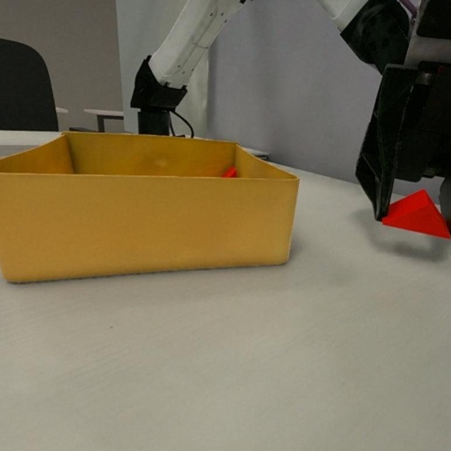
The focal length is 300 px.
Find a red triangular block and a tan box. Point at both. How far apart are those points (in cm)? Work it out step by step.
Red triangular block: at (426, 215), depth ≈ 21.6 cm
Tan box: at (81, 205), depth ≈ 15.9 cm
Offset in the image plane ≈ 21.7 cm
Depth offset = 21.6 - 15.9 = 5.7 cm
Distance = √(offset in the image plane² + depth offset²) = √(21.7² + 5.7²) = 22.4 cm
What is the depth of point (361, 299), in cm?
18.2
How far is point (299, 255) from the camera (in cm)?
23.2
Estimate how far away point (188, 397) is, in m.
0.111
